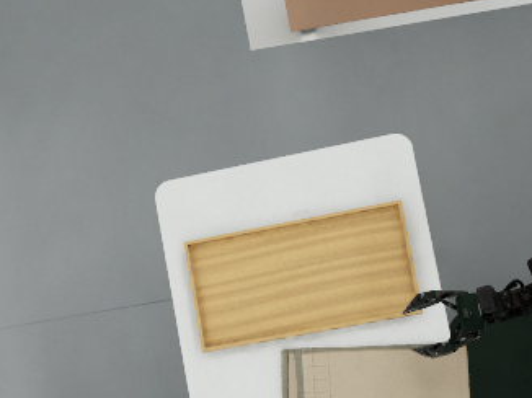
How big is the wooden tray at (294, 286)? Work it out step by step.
True size ≈ 48.2 cm
Edge pixels: (197, 295), (407, 257)
Size in pixels = √((407 − 197)² + (295 − 257)²) = 213 px
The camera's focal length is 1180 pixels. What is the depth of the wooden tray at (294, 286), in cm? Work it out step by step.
Distance = focal length × true size ÷ size in pixels = 1180 × 48.2 ÷ 213 = 267.0 cm
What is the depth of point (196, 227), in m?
2.750
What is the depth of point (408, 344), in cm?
263.5
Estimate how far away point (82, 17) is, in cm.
367.9
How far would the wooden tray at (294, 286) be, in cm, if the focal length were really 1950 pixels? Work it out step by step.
Distance = focal length × true size ÷ size in pixels = 1950 × 48.2 ÷ 213 = 441.3 cm
